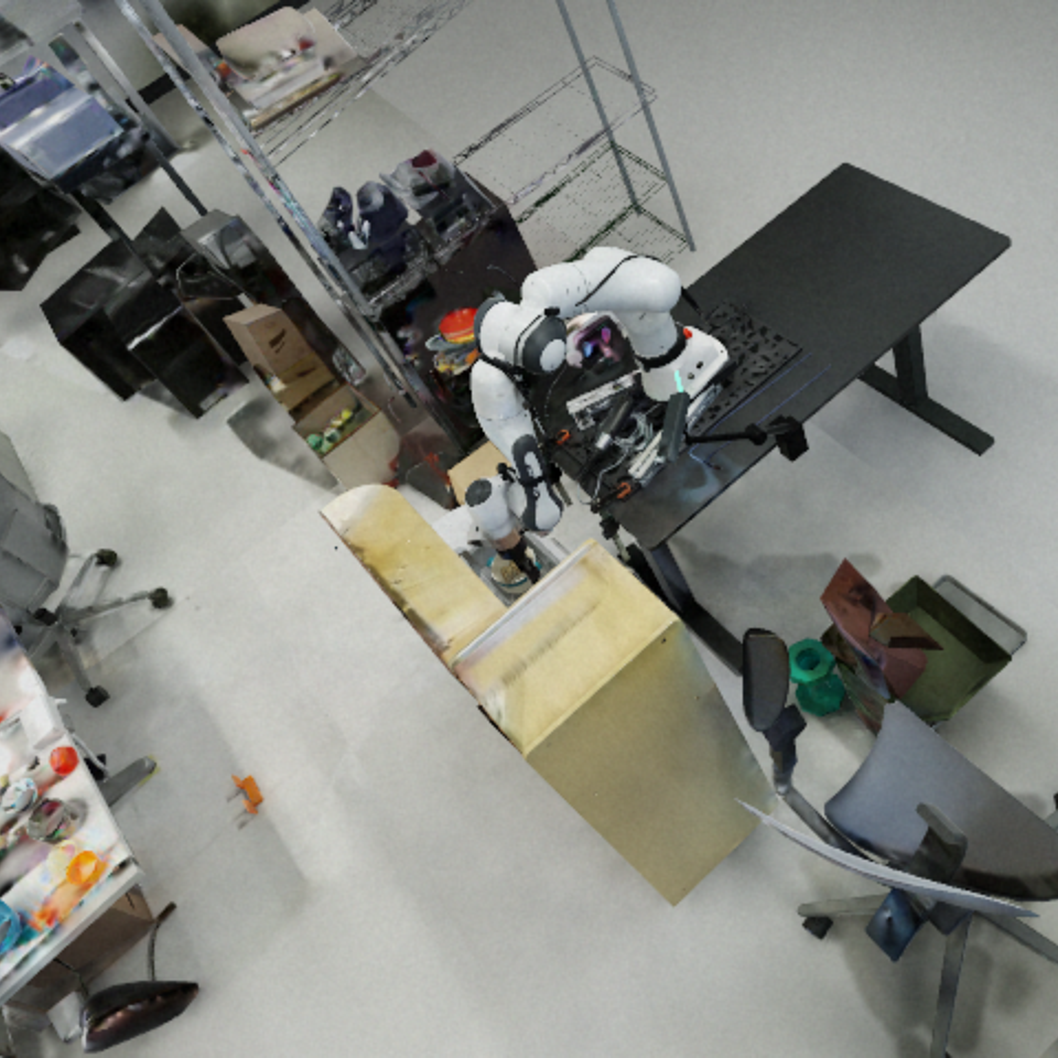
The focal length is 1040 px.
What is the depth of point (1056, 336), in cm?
337.3
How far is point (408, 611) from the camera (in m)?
2.177
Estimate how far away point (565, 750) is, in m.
1.944
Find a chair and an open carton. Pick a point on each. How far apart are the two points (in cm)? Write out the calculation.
Chair: at (929, 840), depth ≈ 206.3 cm
Open carton: at (373, 441), depth ≈ 368.9 cm
Difference across the image ≈ 182.3 cm
Depth difference = 368.9 − 206.3 = 162.6 cm
Total distance = √(difference across the image² + depth difference²) = √(182.3² + 162.6²) = 244.3 cm
